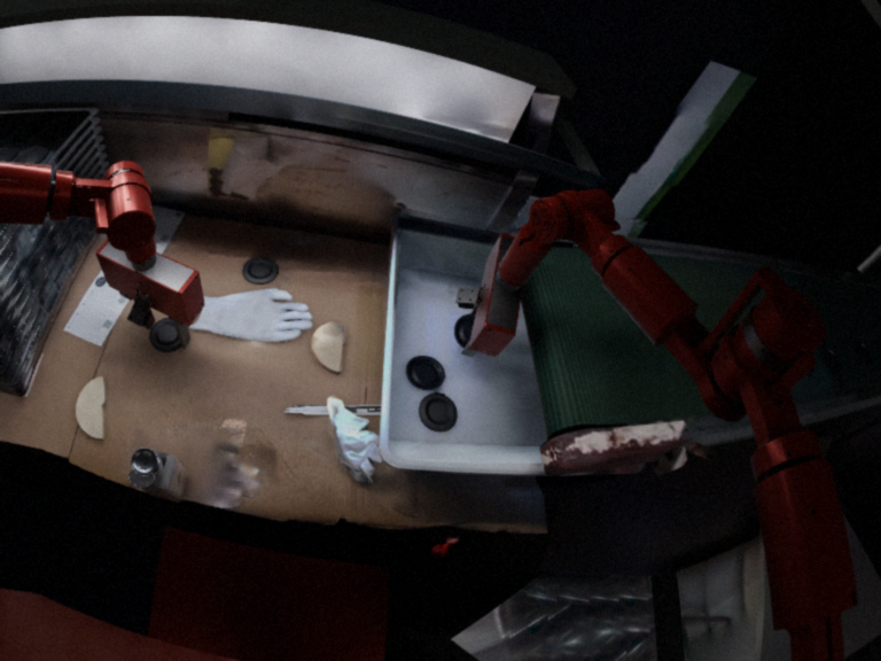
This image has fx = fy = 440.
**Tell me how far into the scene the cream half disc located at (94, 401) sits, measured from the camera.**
51.2 cm

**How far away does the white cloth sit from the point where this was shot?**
58.9 cm

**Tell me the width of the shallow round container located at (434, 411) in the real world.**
6.6 cm

